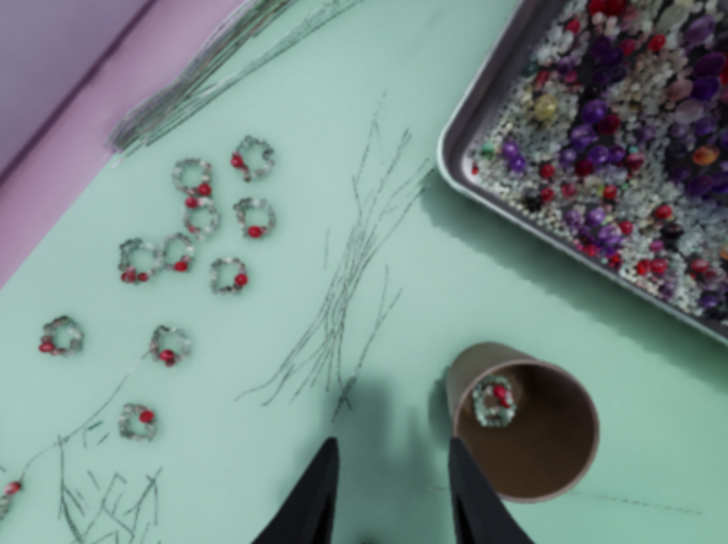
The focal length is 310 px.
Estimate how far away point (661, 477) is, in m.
0.205
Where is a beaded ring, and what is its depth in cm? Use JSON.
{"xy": [154, 351], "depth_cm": 20.6}
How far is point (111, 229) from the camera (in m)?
0.210
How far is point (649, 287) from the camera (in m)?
0.197
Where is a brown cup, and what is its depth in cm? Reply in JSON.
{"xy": [563, 455], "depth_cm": 15.2}
